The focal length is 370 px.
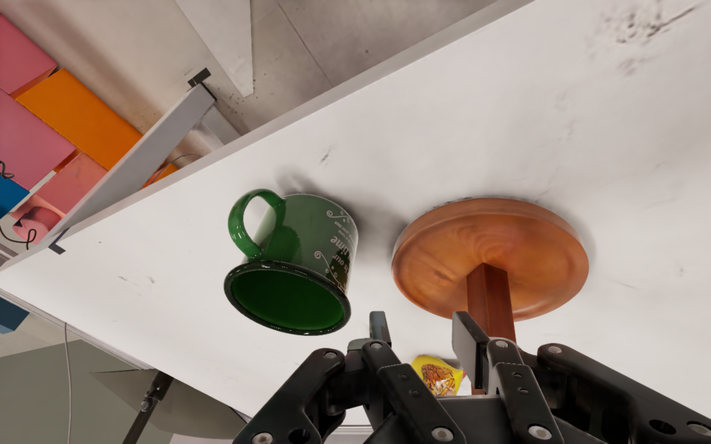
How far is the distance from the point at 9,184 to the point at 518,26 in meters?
0.952

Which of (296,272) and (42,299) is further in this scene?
(42,299)

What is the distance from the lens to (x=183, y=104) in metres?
0.800

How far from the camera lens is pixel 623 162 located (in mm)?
229

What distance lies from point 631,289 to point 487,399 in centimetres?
26.8

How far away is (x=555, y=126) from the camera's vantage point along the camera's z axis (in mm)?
219

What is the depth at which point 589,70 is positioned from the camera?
19.4 centimetres

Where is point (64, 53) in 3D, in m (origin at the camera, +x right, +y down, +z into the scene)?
(-0.673, -0.390, 0.865)

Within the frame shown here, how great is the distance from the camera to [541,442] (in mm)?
94

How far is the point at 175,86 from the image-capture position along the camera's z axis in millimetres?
882

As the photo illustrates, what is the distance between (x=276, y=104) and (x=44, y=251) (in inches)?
22.39

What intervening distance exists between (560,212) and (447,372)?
25.7cm

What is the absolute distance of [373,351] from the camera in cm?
14.8

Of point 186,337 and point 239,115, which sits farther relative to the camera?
point 239,115

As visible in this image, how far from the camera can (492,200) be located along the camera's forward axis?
0.844ft

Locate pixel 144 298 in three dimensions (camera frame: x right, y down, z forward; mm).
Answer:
(-267, 97, 473)

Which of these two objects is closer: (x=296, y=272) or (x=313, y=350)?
(x=296, y=272)
